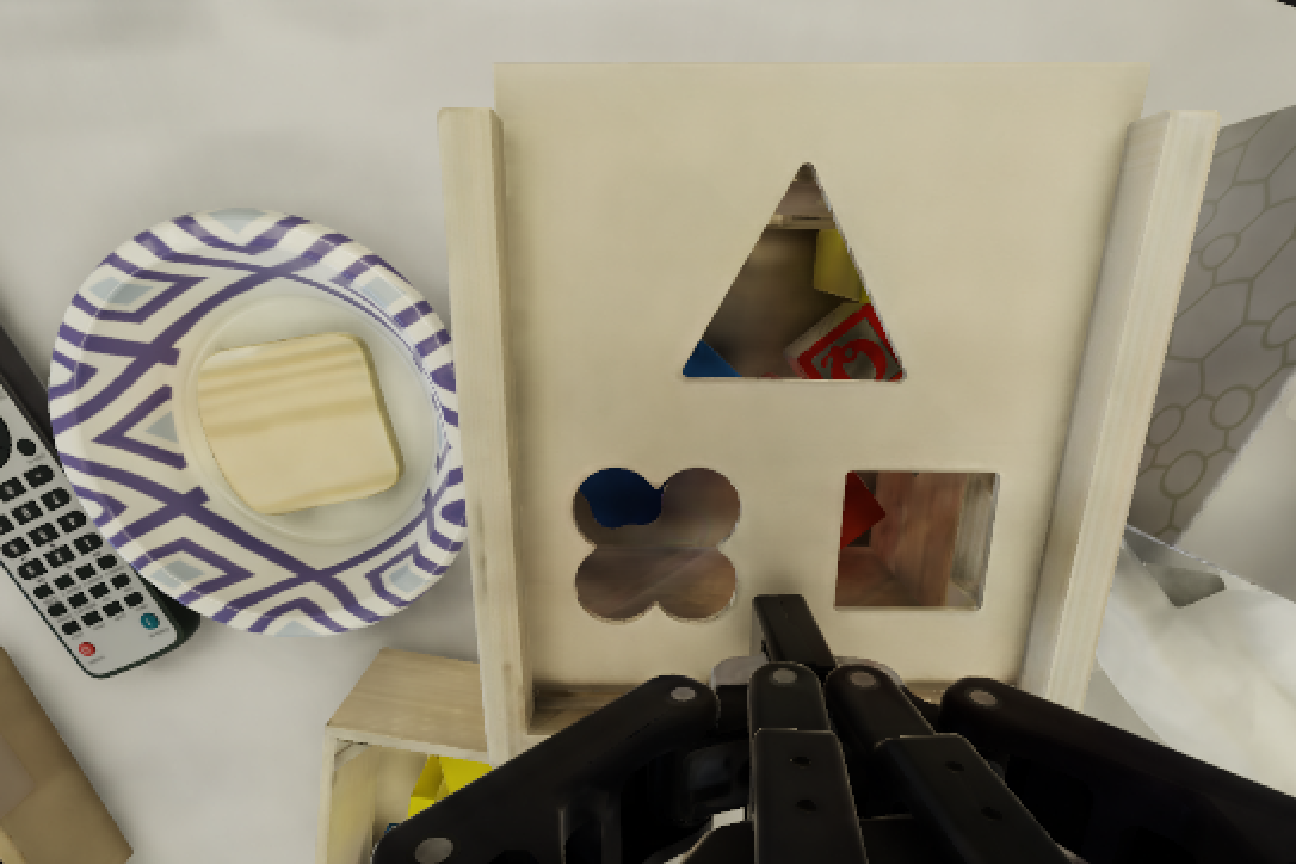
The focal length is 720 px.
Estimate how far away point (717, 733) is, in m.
0.12
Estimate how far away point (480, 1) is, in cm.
24.1
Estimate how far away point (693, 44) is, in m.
0.24
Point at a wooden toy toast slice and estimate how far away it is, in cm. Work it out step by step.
Pixel: (275, 421)
Endpoints: (207, 441), (386, 405)
Size in the image = √((386 - 207)² + (441 - 405)²) = 183 px
Physical size ≈ 7.1 cm
Depth = focal length × physical size / size in the image = 720 × 7.1 / 183 = 27.9 cm
